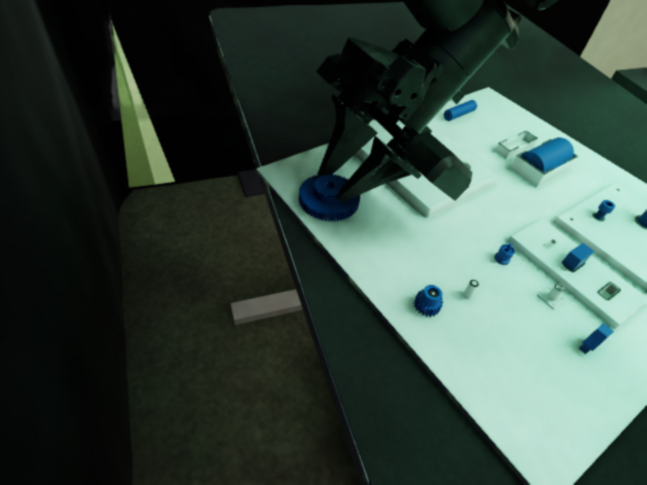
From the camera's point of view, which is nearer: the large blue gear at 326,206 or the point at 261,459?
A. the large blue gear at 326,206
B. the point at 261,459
A.

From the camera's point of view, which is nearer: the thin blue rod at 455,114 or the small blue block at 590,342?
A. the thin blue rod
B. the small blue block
B.

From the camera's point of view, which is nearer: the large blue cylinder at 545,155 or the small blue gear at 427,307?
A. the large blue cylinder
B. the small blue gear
B.

